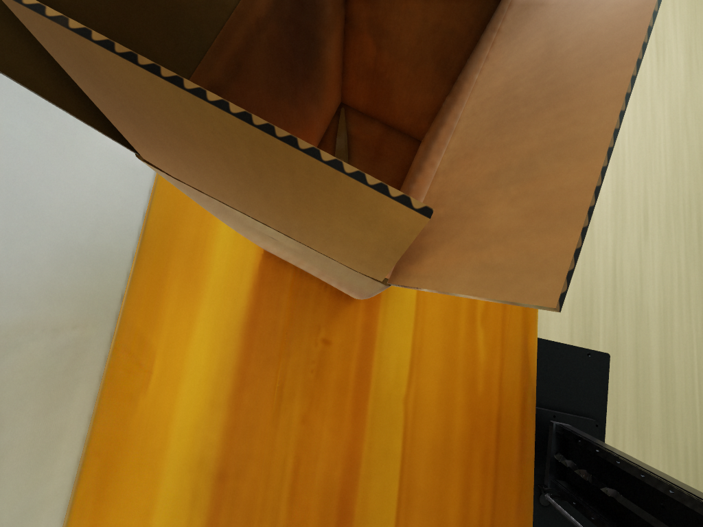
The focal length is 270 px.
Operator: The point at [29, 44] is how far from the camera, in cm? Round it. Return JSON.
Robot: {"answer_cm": 9}
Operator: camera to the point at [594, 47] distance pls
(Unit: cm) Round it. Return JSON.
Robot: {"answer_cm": 9}
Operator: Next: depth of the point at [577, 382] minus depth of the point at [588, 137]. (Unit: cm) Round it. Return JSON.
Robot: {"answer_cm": 64}
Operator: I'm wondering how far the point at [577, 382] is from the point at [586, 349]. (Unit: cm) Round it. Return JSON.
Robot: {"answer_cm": 9}
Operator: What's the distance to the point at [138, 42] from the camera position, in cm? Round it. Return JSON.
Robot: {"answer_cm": 11}
